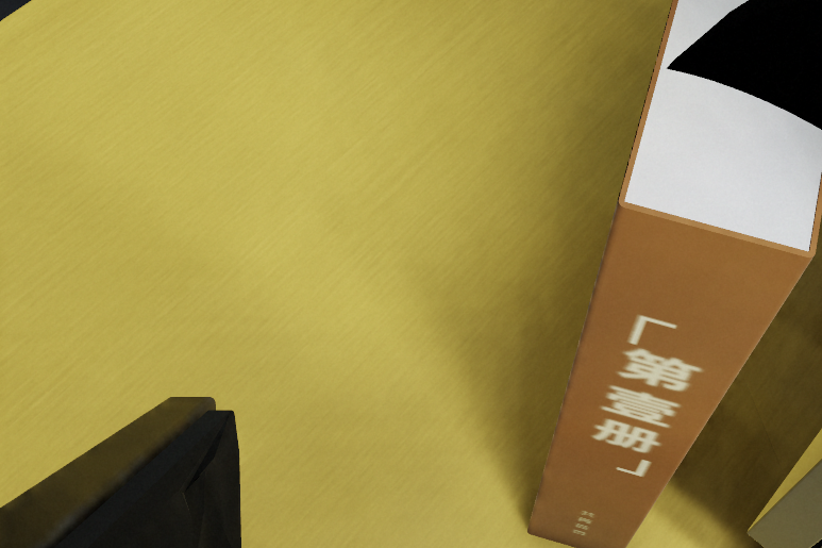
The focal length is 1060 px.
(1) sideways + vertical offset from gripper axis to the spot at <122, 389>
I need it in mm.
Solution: 188 mm left; 83 mm down
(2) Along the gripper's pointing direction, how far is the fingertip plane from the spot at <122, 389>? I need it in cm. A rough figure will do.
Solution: About 36 cm
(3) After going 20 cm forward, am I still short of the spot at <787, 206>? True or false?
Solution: False
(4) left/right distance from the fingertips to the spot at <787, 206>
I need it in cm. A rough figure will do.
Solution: 4 cm right
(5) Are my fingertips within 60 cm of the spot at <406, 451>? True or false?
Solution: True
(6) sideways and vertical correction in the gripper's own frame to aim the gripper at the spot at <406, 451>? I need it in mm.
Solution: 65 mm left; 108 mm down
